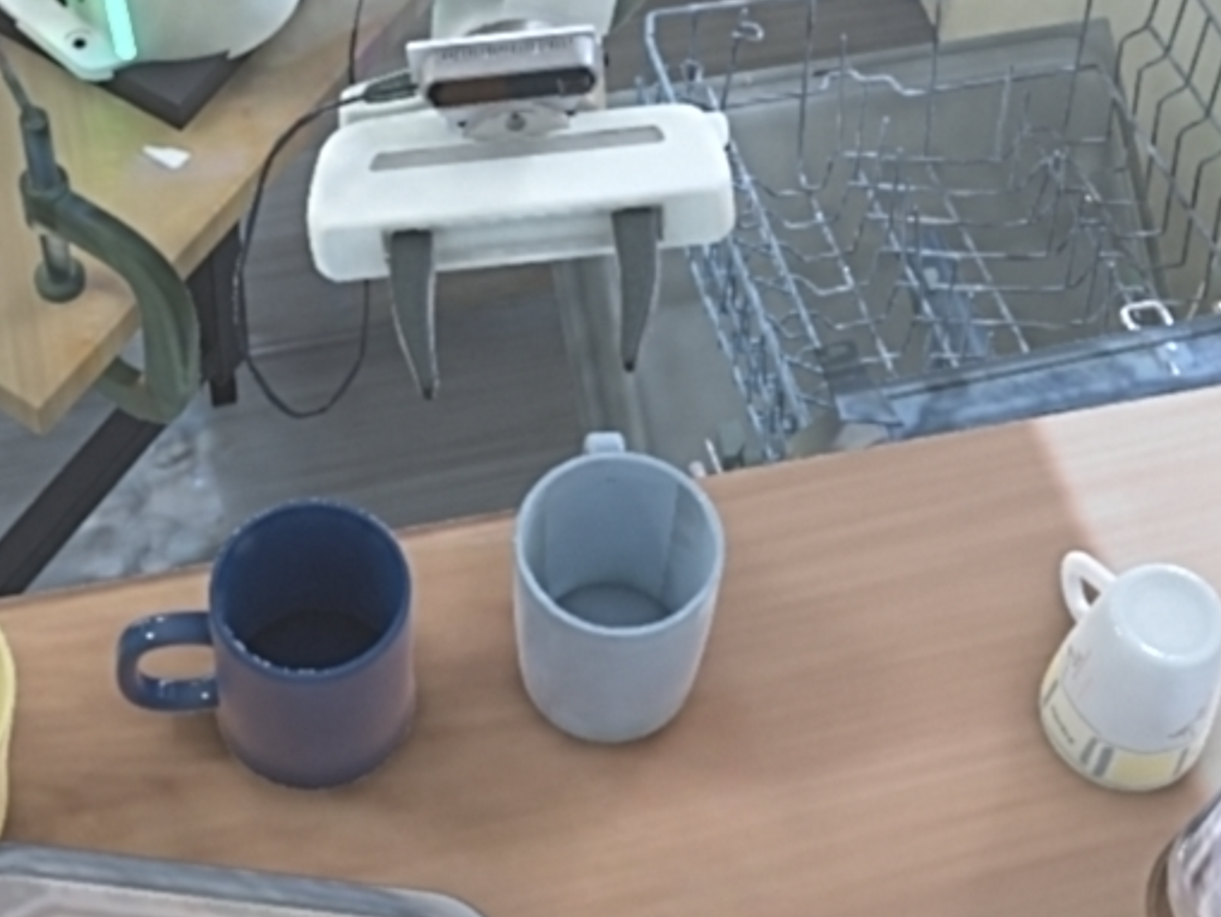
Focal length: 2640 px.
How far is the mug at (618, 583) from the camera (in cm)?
110.2
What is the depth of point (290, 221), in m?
2.403
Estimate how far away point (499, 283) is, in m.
2.376
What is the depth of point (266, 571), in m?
1.094
